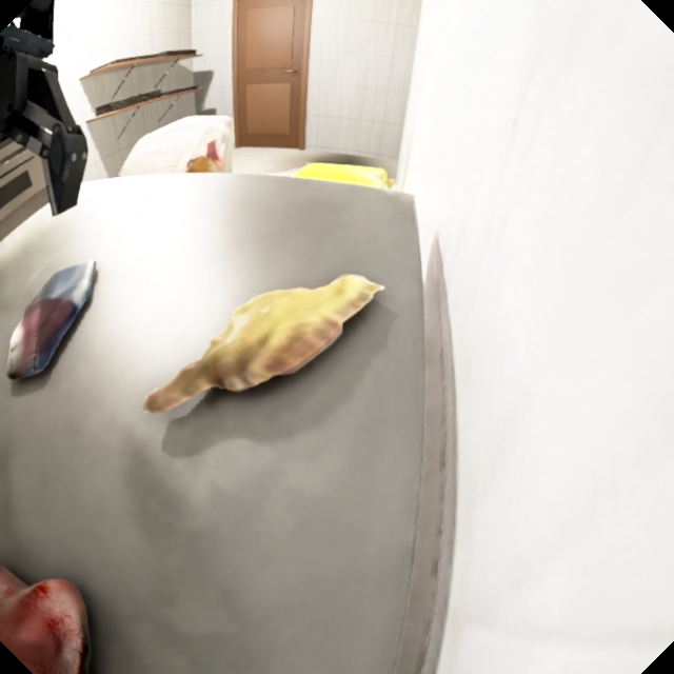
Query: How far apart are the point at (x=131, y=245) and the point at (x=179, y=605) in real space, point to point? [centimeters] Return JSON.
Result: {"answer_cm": 28.3}
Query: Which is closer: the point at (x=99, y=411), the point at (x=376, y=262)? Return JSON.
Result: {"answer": "point at (x=99, y=411)"}
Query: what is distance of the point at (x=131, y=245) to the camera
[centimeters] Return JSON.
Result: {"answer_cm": 24.2}
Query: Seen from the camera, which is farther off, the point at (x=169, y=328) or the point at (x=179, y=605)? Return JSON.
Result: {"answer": "point at (x=169, y=328)"}
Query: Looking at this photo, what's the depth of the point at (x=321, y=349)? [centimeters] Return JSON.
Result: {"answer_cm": 17.1}
